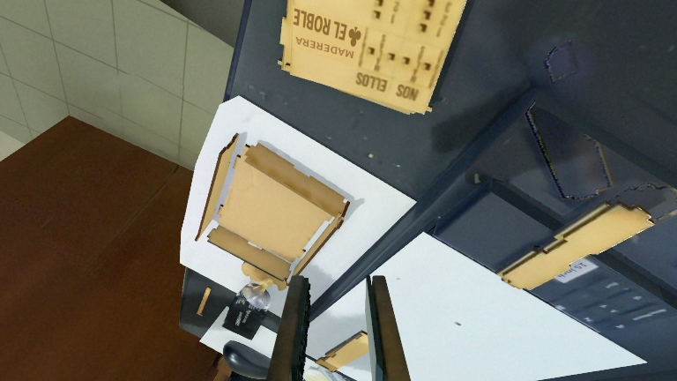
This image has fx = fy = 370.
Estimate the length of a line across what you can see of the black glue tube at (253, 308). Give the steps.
Physical size: about 4.7 cm
Edge pixels: (233, 299), (266, 315)
Apparent size = sqrt((266 - 233)^2 + (315 - 299)^2) = 37 px
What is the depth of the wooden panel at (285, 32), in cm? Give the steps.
Physical size: about 3.3 cm
Edge pixels: (284, 69), (286, 12)
Apparent size = sqrt((286 - 284)^2 + (69 - 12)^2) = 57 px
Distance = focal length * physical size / apparent size = 370 * 3.3 / 57 = 21.4 cm
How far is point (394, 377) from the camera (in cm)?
12.1
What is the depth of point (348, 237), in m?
0.325
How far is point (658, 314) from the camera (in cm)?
23.5
